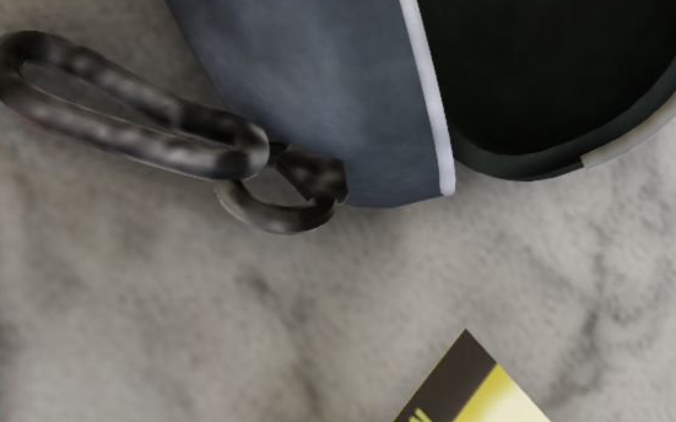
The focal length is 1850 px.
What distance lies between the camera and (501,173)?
11.06 inches

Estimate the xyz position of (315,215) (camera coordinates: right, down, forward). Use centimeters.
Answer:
(-0.3, 0.1, 24.2)

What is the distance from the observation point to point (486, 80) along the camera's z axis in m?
0.302

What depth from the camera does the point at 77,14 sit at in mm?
268

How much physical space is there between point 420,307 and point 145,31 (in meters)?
0.059

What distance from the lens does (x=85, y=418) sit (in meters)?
0.242

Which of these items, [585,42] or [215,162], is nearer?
[215,162]

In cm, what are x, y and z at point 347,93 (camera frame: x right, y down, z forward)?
(0.1, -1.5, 23.9)

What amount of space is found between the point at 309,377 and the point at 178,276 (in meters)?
0.024

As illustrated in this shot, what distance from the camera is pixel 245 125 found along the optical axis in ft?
0.806

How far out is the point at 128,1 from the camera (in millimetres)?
274

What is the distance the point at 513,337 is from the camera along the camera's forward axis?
290 mm

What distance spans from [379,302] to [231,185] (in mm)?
45

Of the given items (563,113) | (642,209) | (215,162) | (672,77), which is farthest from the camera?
(642,209)

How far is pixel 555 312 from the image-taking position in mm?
297

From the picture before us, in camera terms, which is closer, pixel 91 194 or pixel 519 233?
pixel 91 194
